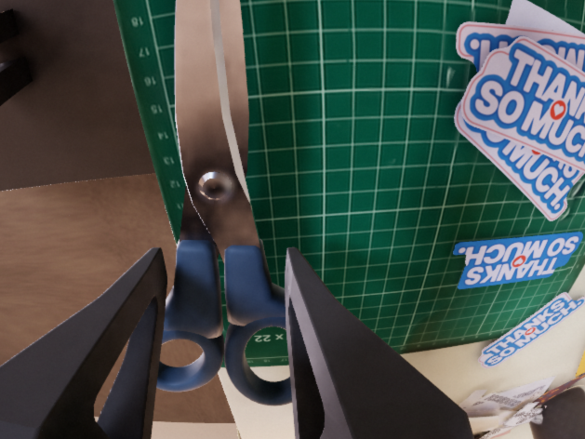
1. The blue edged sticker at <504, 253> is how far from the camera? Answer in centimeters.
It's about 17.3 cm away.
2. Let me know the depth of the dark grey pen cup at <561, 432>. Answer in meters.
It's roughly 0.294 m from the lens.
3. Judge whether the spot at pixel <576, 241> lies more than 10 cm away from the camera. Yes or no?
yes
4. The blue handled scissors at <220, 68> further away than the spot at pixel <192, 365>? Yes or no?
no
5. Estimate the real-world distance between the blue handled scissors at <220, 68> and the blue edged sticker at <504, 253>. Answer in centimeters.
15.9 cm or so.
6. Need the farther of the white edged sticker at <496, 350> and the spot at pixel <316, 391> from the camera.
The white edged sticker at <496, 350> lies farther out.
